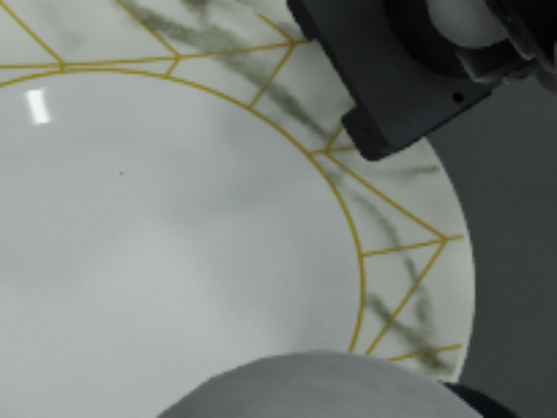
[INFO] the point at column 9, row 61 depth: 1155 mm
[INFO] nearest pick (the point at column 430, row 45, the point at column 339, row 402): The point at column 339, row 402
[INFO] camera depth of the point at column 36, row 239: 1122 mm
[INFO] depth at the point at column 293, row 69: 1159 mm
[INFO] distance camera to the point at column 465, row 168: 1460 mm
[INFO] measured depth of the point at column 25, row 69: 1154 mm
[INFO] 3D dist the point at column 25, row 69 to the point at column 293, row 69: 96 mm
